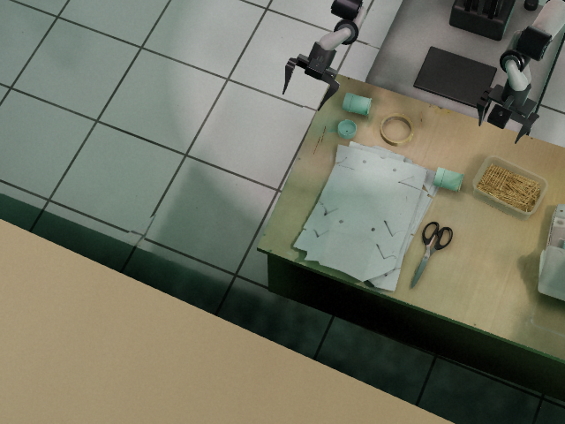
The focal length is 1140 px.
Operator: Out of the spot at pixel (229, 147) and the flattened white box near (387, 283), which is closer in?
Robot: flattened white box near (387, 283)
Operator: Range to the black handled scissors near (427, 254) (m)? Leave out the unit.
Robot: 2.8
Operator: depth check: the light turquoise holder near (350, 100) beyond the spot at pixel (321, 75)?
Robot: Yes.
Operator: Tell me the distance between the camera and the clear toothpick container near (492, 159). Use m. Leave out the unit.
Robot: 2.9
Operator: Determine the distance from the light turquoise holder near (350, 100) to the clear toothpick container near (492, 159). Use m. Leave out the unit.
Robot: 0.4
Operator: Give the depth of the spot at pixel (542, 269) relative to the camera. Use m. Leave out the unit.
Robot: 2.8
